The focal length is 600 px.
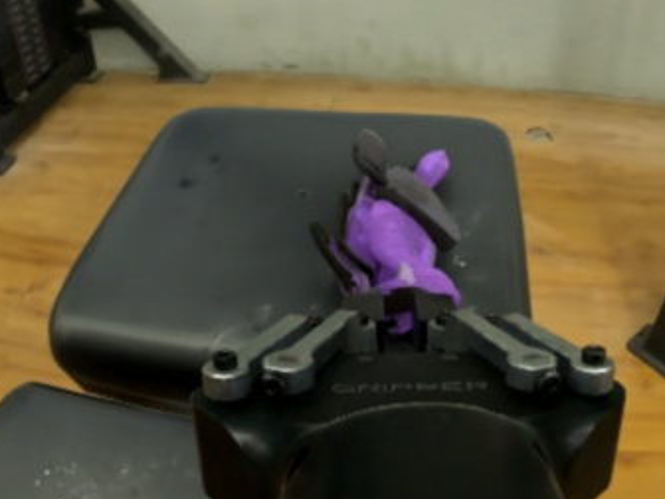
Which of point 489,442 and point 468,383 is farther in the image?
point 468,383

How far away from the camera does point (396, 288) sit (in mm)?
222

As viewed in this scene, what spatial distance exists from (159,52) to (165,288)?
131.7cm

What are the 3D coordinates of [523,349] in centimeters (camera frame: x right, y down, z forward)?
(4.2, 2.3, 12.7)

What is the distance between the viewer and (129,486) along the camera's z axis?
20.5cm

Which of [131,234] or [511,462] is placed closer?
[511,462]

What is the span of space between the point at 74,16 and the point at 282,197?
4.534ft

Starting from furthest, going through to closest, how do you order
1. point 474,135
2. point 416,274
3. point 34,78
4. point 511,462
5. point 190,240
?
point 34,78 > point 474,135 > point 190,240 > point 416,274 > point 511,462

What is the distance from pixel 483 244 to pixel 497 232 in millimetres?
12

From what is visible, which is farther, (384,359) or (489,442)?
(384,359)

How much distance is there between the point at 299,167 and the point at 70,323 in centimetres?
15.3

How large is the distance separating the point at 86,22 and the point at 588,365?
159.8 cm

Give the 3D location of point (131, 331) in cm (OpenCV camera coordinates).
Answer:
(-9.2, 3.8, 26.3)

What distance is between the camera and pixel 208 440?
118 mm

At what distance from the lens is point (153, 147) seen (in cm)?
36.9

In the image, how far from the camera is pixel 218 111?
395mm

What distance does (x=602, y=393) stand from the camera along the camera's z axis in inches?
4.47

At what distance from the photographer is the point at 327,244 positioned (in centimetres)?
25.0

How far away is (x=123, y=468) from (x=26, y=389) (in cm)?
6.3

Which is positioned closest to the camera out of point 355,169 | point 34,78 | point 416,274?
point 416,274

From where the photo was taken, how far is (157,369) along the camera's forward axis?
25.9 centimetres

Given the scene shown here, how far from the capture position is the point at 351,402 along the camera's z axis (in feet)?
0.394

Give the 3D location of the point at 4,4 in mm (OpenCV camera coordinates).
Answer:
(-732, -513, 1110)
